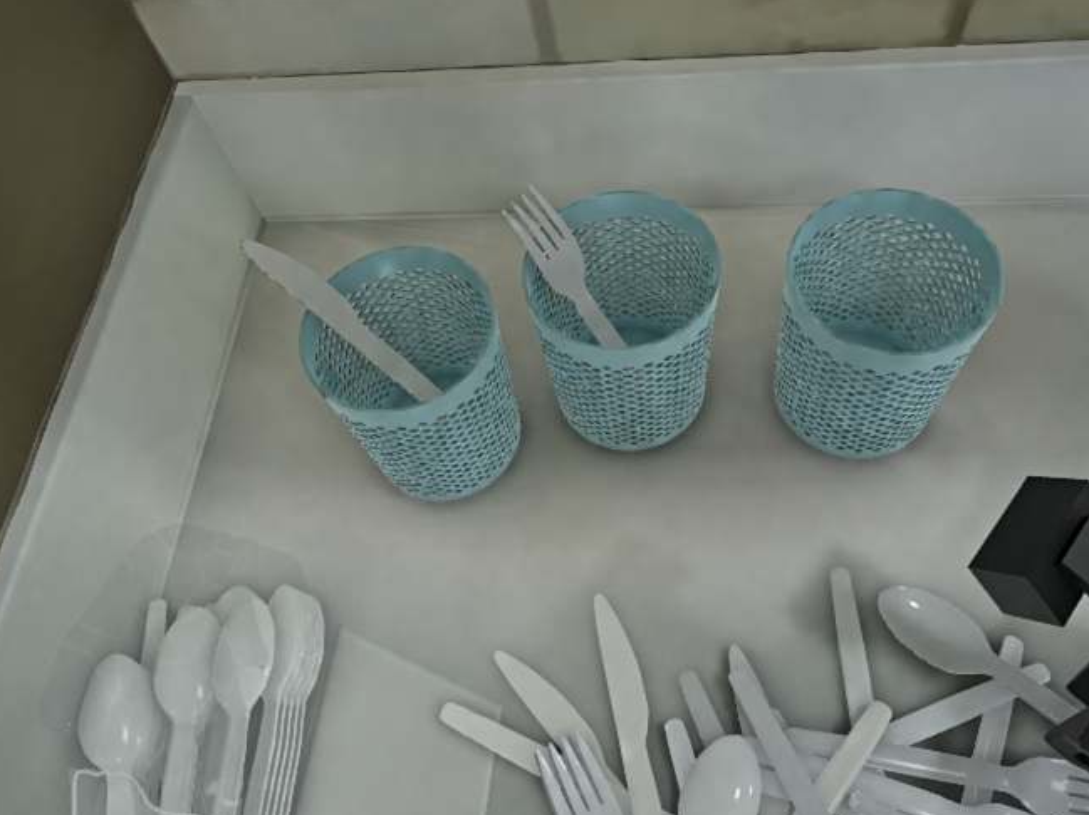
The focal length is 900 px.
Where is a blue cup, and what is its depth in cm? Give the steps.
Pixel: (588, 393)
Opposite edges: (621, 191), (621, 449)
Apparent size = 449 - 191 = 258 px
True size: about 13.4 cm
Distance from the camera = focal length * true size / apparent size = 900 * 13.4 / 258 = 46.7 cm
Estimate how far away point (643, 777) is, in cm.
40.1
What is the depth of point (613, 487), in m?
0.48
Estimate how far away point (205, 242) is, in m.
0.53
